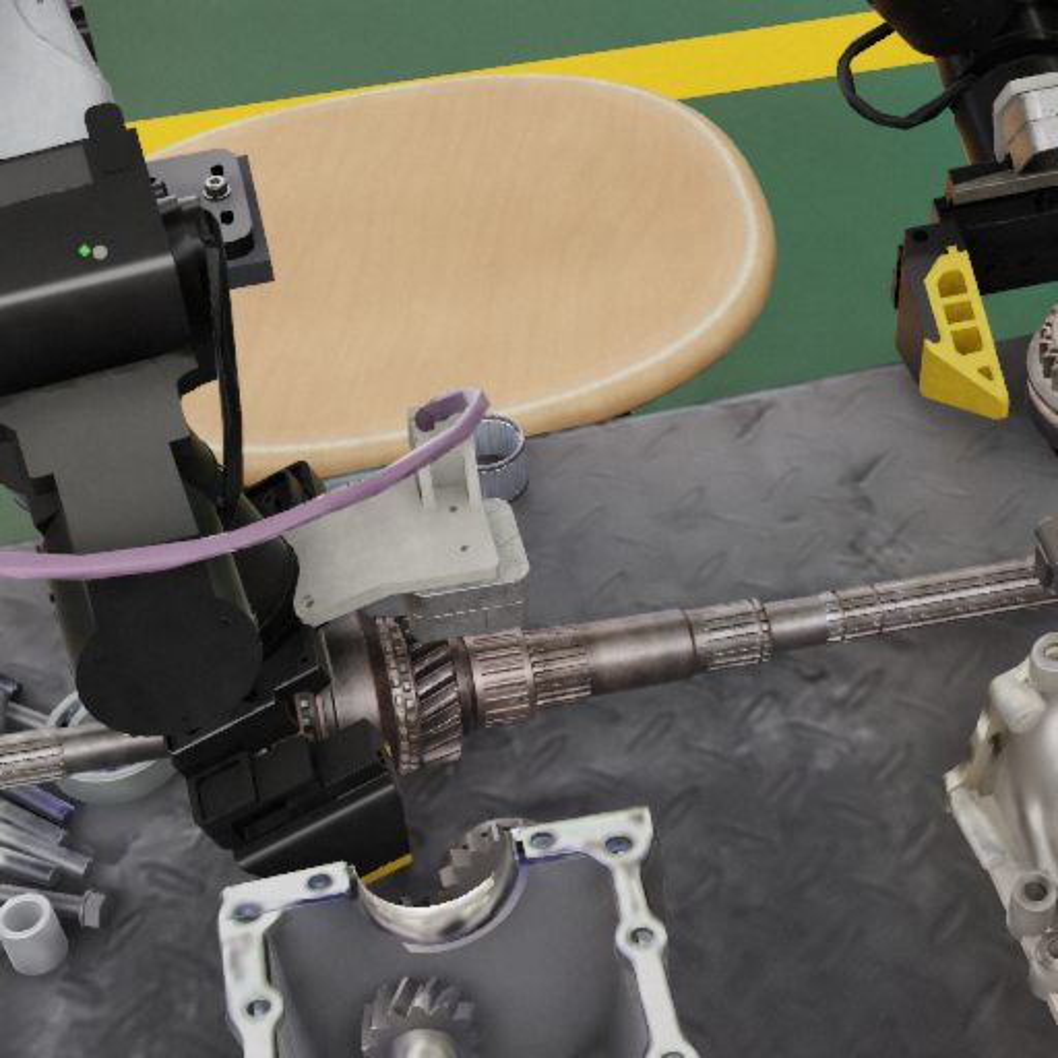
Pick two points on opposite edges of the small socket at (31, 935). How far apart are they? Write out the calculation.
True span: about 2.8 cm
Edges: (14, 897), (48, 971)
Span in pixels = sqrt((48 - 14)^2 + (971 - 897)^2) = 81 px
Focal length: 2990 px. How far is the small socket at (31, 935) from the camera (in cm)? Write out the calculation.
Distance from the camera = focal length * true span / span in pixels = 2990 * 2.8 / 81 = 103.4 cm
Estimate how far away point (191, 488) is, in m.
0.922
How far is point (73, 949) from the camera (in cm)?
103.9
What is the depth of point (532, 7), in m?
2.654
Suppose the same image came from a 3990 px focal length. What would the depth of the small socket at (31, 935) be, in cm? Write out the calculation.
Distance from the camera = focal length * true span / span in pixels = 3990 * 2.8 / 81 = 137.9 cm
